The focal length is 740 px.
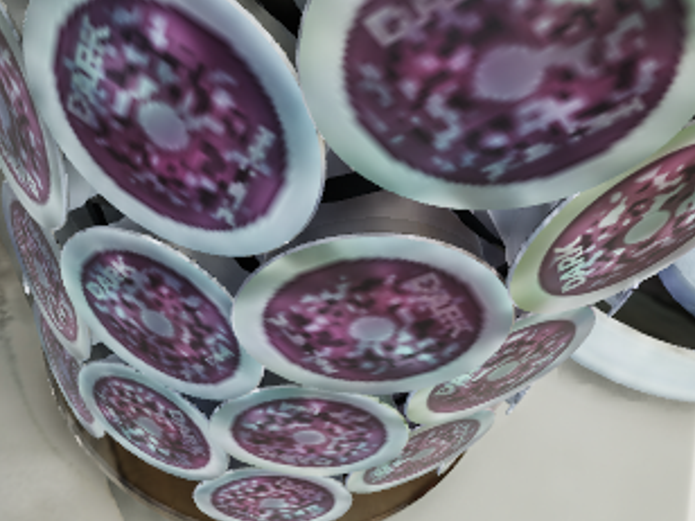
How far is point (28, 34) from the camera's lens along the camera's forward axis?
112mm

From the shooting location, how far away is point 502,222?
126 mm

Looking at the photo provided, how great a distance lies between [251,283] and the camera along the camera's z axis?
0.421 ft

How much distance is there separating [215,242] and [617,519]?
26.9cm

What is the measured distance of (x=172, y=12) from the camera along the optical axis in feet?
0.319

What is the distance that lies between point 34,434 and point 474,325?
0.210 meters

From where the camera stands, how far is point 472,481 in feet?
1.038

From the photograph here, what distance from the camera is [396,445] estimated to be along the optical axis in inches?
7.58

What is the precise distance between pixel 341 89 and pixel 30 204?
0.310 ft

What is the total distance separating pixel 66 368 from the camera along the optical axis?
0.246 metres

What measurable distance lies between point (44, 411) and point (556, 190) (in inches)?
9.62

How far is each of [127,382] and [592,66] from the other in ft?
0.514

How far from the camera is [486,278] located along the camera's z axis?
0.126 m

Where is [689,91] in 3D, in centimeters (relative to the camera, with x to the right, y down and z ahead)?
(4.1, -2.0, 8.8)

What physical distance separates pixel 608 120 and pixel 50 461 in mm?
253

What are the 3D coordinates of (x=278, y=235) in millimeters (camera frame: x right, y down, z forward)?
(-11, -4, 116)

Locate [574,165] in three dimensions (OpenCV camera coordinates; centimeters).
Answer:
(3.0, -1.3, 9.9)

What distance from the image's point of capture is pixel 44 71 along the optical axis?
116 millimetres
